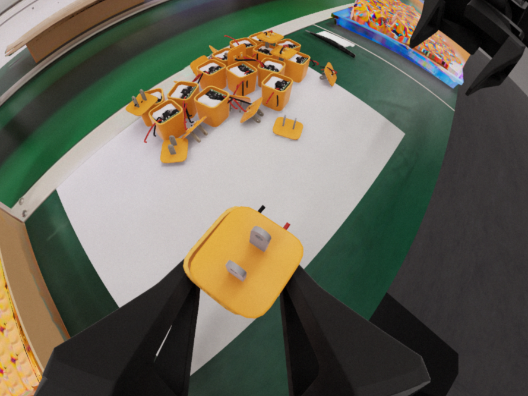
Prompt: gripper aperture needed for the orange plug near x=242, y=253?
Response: That'd be about 3.1 centimeters.

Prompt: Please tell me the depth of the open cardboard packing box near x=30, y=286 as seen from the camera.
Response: Estimated at 15.4 centimeters.

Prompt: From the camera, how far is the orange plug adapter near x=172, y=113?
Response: I'd estimate 24.6 centimeters.

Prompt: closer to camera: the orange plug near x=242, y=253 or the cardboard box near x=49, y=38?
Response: The orange plug, I think.

